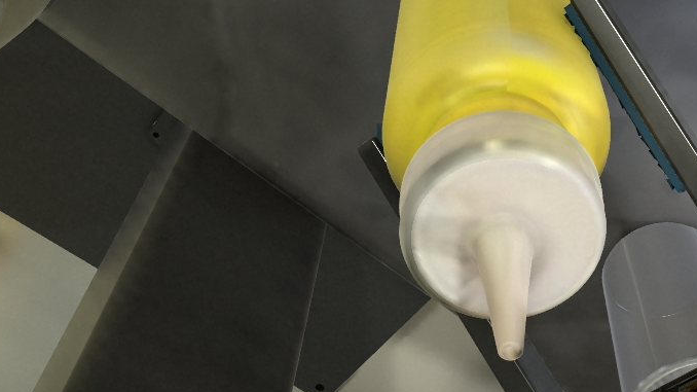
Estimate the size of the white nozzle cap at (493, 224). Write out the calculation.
Real size ≈ 4.3 cm
Opposite edges: (430, 296), (572, 135)
Size in pixels = √((572 - 430)² + (296 - 135)²) = 215 px
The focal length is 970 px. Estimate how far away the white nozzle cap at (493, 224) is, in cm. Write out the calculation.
Distance from the camera = focal length · real size / size in pixels = 970 · 4.3 / 215 = 19.4 cm
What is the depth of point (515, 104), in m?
0.205
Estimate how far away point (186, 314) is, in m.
0.641
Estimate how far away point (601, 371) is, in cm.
55.0
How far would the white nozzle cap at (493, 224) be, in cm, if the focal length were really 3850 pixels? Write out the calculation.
Distance from the camera = focal length · real size / size in pixels = 3850 · 4.3 / 215 = 77.0 cm
